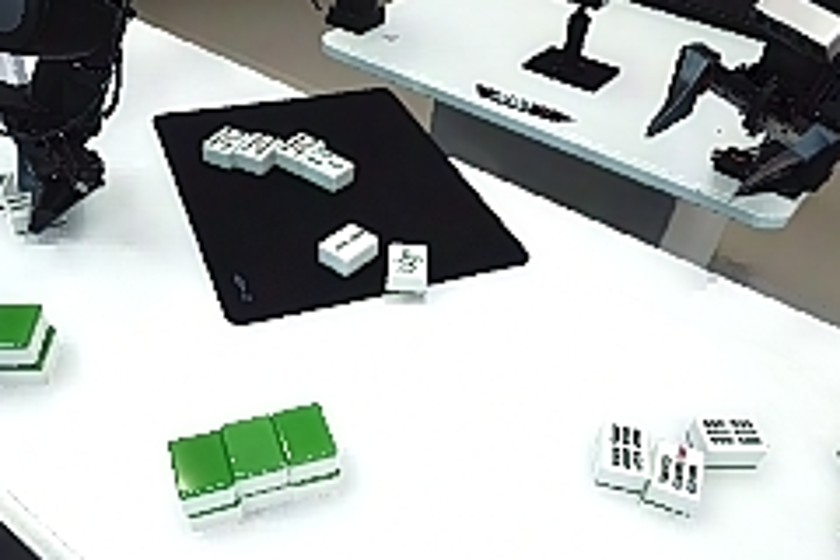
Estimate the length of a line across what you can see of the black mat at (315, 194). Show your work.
True size ≈ 28.6 cm
Opposite edges: (189, 223), (454, 164)
Size in the image = √((454 − 189)² + (223 − 164)²) = 271 px
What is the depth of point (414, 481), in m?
0.498
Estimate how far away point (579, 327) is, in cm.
62.0
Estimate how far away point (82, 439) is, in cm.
50.5
